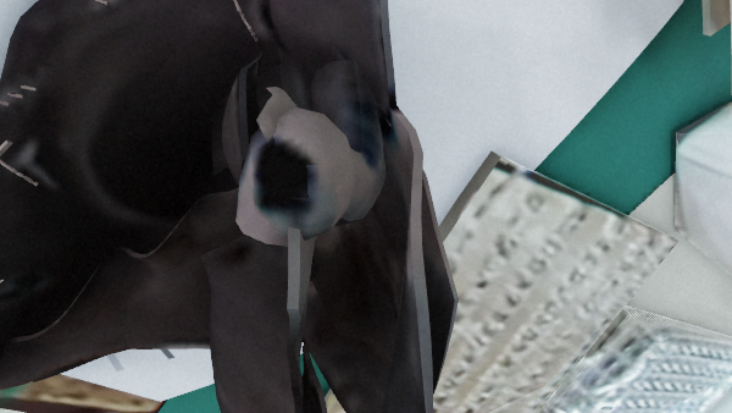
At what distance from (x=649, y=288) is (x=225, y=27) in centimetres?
33.6

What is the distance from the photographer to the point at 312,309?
19.0cm

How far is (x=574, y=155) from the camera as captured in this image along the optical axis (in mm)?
252

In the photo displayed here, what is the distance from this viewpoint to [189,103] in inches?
5.76

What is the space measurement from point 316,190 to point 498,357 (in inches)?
9.96

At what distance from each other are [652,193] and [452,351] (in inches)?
6.06

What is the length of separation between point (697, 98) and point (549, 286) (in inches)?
5.21

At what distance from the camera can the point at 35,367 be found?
17.2 centimetres

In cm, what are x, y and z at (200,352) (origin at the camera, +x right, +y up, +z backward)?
(-7.5, -6.7, -22.3)

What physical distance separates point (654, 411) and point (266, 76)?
446mm

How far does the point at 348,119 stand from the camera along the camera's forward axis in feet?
0.349

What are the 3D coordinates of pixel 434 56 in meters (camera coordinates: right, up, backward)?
(0.027, 0.059, -0.191)

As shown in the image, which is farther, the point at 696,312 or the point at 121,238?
the point at 696,312

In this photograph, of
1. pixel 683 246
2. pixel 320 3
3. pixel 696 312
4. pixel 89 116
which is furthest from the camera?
pixel 696 312

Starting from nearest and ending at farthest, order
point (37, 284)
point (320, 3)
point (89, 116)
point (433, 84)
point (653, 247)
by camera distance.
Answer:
point (320, 3), point (89, 116), point (37, 284), point (433, 84), point (653, 247)

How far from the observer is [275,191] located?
3.04 inches

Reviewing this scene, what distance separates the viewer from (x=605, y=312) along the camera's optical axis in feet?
1.036

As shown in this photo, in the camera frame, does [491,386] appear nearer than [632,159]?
No

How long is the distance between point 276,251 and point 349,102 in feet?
0.149

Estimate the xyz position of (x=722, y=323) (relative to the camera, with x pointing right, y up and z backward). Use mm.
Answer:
(311, -102, -416)

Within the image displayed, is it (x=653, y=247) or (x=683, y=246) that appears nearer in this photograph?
(x=653, y=247)

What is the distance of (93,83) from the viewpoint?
13.7 cm

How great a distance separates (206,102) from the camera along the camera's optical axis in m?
0.149
